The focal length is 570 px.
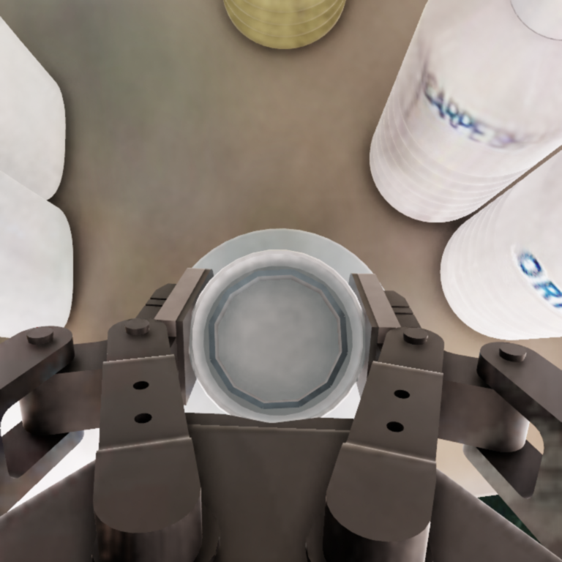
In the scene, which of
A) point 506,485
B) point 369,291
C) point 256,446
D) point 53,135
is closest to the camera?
point 256,446

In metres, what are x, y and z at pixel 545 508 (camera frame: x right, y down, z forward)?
(0.046, 0.039, 0.098)

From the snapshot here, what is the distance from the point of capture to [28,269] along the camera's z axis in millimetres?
304

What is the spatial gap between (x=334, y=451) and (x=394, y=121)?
24.4 cm

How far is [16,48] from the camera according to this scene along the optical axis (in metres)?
0.315

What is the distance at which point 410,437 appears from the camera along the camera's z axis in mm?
79

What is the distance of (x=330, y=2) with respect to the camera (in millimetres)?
354

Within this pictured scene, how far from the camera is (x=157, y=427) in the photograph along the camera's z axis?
0.262 feet

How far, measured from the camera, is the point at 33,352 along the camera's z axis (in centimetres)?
10.9

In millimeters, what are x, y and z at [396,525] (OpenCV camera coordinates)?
(13, 26, 61)

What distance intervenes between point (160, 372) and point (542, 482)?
2.68 inches

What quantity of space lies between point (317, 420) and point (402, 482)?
28 mm

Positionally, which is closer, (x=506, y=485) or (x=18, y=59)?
(x=506, y=485)

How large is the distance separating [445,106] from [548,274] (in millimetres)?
80

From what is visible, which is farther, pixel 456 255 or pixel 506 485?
pixel 456 255

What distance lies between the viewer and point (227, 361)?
14.3 centimetres

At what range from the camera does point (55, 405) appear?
114mm
